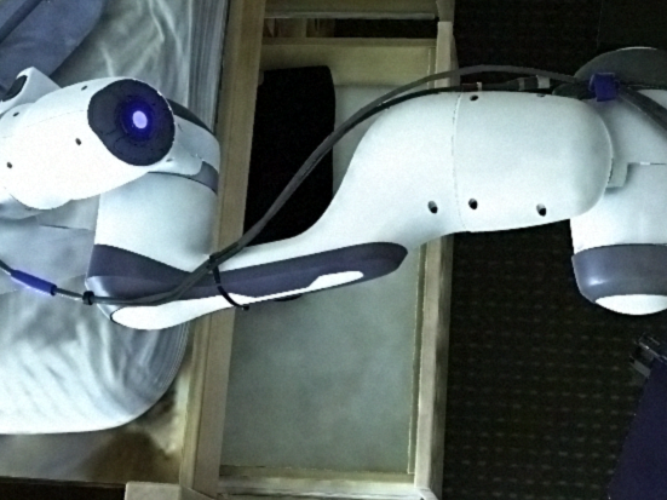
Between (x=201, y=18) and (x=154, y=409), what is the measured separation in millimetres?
435

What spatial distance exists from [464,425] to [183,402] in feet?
3.171

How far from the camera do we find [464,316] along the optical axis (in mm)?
2522

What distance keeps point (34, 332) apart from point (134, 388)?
121 mm

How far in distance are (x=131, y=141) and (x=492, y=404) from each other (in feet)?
4.913

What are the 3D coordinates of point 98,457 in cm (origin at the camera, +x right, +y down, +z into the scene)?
(-26.1, 23.0, 159.6)

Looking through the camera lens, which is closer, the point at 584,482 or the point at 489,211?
the point at 489,211

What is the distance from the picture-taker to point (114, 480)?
62.46 inches

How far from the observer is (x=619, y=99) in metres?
1.127

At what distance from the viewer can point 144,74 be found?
1445 mm

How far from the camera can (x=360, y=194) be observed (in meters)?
1.100

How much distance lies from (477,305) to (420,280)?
711mm

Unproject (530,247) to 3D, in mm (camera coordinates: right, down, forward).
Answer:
(350, -4, 2538)

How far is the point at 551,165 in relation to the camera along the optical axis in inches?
41.89

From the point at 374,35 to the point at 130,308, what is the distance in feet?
5.358

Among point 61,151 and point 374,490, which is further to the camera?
point 374,490

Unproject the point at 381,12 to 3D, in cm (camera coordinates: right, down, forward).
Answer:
(7.1, -34.6, 208.6)

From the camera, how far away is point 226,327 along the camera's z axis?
1.673 metres

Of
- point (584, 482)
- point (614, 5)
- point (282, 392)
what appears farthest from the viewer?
point (584, 482)

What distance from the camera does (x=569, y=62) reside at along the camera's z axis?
261.9 cm

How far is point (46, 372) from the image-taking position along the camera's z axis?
4.630ft

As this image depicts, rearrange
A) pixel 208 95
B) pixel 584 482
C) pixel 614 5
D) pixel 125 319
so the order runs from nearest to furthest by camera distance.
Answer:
pixel 125 319
pixel 208 95
pixel 614 5
pixel 584 482

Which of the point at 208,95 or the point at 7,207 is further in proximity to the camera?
the point at 208,95
